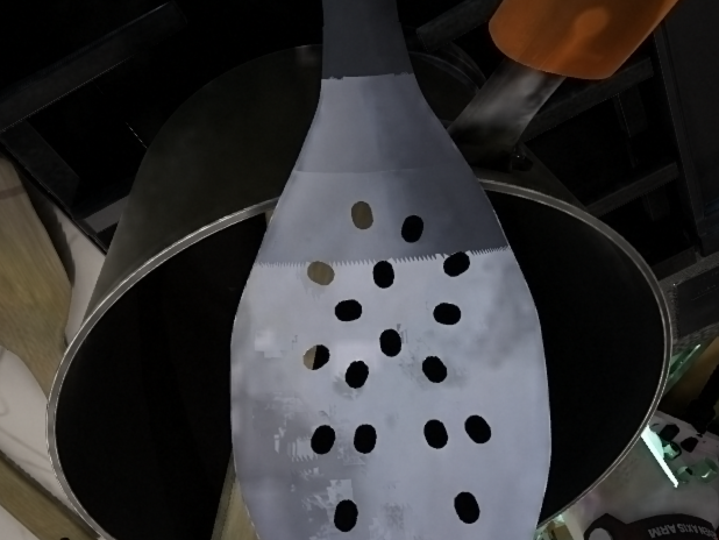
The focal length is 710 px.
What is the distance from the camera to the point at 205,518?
0.900 ft

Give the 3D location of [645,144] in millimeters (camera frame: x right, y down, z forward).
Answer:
(146, -64, 354)

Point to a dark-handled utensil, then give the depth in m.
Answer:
(391, 128), 0.161 m

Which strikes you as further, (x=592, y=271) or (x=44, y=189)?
(x=44, y=189)

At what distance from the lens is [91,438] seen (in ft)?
0.763

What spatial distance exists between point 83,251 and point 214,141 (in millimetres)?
173

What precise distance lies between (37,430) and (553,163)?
1.104 feet

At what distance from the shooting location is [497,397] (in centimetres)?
15.5

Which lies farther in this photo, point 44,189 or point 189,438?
point 44,189

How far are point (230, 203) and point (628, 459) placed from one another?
0.653 meters

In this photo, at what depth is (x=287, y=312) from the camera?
0.161 metres

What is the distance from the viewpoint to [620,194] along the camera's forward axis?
0.344 meters

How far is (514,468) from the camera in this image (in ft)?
0.493

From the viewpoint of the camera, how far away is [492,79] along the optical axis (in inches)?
6.04

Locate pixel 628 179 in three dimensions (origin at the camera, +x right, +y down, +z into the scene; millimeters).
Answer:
(133, -45, 344)

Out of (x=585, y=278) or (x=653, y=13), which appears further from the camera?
(x=585, y=278)

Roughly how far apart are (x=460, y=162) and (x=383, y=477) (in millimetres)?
72

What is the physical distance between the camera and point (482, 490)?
0.151 metres
